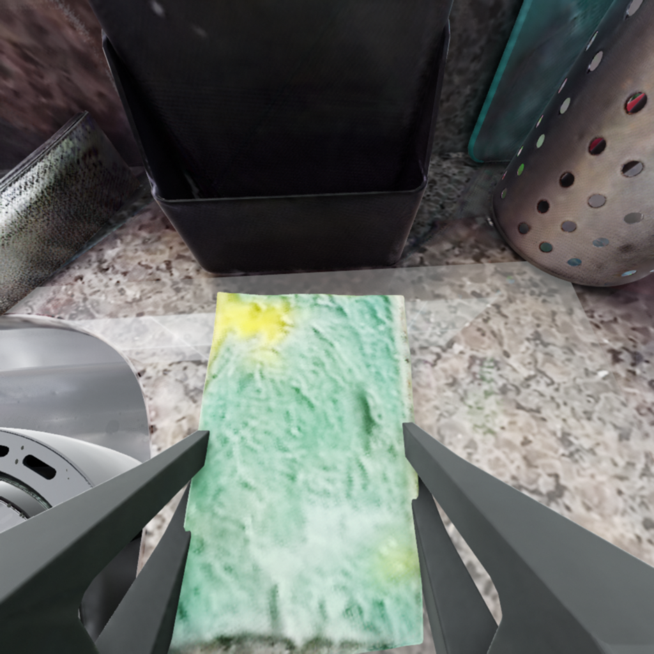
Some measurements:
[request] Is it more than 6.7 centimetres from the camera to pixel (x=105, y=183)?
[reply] yes
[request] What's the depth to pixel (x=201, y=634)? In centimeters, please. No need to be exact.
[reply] 7 centimetres
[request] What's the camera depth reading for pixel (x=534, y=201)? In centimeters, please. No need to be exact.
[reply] 14 centimetres
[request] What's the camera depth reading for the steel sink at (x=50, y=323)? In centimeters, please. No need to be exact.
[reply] 15 centimetres
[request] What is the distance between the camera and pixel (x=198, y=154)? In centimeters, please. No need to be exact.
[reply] 13 centimetres
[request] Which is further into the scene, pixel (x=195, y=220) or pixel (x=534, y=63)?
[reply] pixel (x=534, y=63)
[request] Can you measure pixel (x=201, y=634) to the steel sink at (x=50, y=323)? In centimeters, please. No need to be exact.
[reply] 16 centimetres
